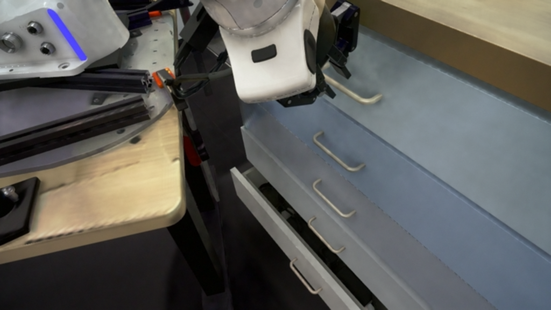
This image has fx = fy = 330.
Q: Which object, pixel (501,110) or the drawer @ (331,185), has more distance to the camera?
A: the drawer @ (331,185)
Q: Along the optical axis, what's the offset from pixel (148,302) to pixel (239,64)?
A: approx. -75.6 cm
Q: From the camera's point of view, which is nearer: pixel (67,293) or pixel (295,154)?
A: pixel (295,154)
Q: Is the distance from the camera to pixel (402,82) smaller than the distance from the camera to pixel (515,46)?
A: no
